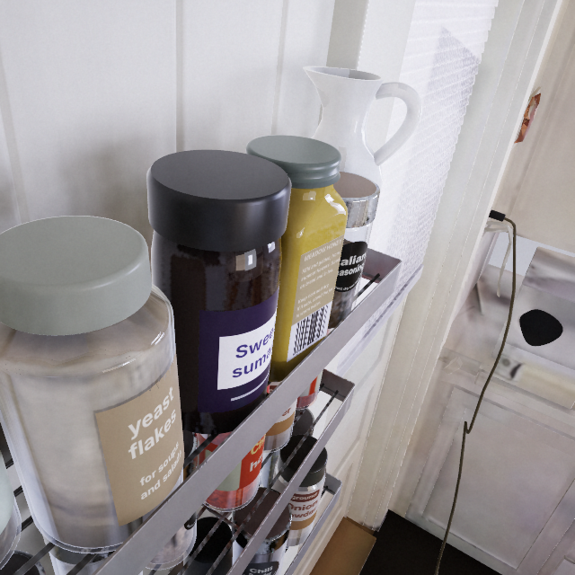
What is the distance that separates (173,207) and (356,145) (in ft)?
0.528

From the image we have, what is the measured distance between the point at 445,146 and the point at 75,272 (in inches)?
41.48

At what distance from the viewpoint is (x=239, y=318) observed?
19.1cm

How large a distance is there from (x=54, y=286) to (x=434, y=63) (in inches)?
31.58

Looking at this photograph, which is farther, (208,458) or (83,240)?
(208,458)

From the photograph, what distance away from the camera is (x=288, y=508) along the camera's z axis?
0.377 m

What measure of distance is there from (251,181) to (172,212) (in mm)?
31

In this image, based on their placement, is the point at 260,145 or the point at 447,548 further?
the point at 447,548

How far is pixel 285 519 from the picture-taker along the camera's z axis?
0.369m

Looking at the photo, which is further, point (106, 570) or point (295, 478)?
point (295, 478)

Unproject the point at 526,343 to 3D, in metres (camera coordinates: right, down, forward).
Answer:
(0.692, 0.162, 1.440)

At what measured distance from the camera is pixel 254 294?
19.0 centimetres

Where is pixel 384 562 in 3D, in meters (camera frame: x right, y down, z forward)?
(0.370, 1.044, 1.889)

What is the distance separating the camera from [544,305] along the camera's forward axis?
1370mm

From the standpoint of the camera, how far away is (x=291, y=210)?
212 mm

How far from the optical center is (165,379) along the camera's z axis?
0.159 metres

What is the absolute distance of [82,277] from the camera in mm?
130
